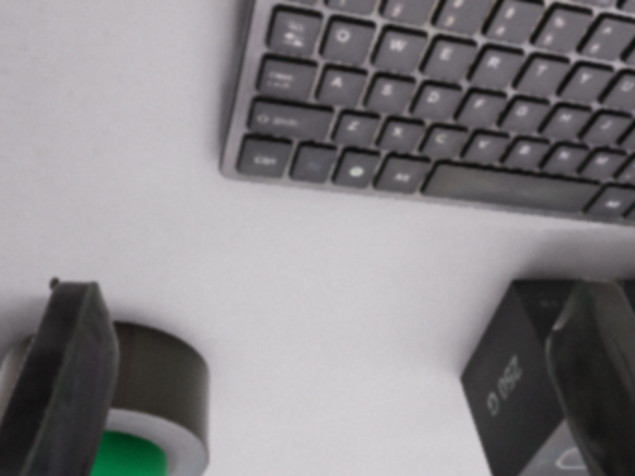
Along the optical axis, the surface at (402, 184) is offset behind the surface at (128, 71) by 4 cm.
Between the surface at (587, 158) and the surface at (91, 93), the more distant from the lens is the surface at (587, 158).
The surface at (0, 162) appears at a camera distance of 23 cm.
From the viewpoint of this photo, the surface at (230, 458) is 44 cm away.
